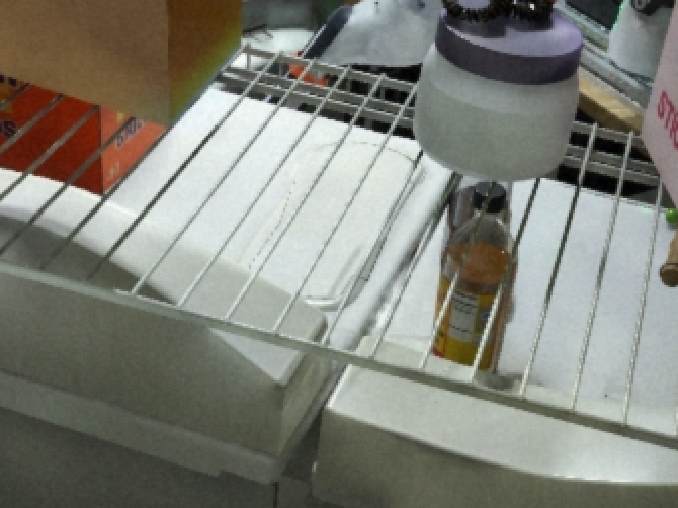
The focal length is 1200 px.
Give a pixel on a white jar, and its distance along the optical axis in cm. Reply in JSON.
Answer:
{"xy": [523, 126], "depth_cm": 70.6}

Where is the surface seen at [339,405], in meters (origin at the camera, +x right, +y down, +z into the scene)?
(0.000, 0.114, 0.906)

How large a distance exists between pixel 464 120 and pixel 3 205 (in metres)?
0.41

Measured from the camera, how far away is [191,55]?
0.74 m

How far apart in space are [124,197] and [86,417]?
1.015ft

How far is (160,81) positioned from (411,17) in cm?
79.0

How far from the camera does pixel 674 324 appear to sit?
3.799 ft

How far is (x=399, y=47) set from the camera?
4.898 ft

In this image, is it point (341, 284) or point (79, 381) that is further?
point (341, 284)

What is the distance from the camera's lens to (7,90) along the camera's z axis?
3.983 ft

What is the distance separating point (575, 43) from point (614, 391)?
44.5 centimetres

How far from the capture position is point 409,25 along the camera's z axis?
58.05 inches

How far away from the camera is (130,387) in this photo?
3.193ft

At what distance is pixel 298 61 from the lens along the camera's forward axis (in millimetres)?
852

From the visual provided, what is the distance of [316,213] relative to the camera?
123.7cm

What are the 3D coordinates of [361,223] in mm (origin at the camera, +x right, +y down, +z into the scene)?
(23, -31, 1232)
